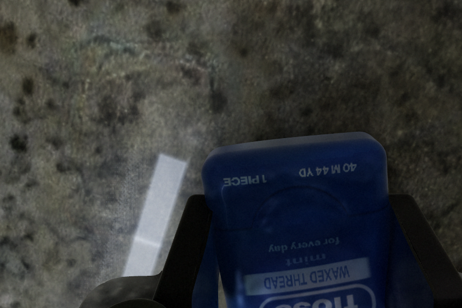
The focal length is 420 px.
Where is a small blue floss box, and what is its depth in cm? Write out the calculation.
Position in the image: (305, 245)
Opposite edges: (215, 245), (389, 236)
Span in the image = √((389 − 215)² + (245 − 236)²) = 174 px
Real span ≈ 3.8 cm
Distance = focal length × real span ÷ span in the image = 420 × 3.8 ÷ 174 = 9.2 cm
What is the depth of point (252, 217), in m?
0.09
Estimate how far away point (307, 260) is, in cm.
9.1
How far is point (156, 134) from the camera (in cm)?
13.4
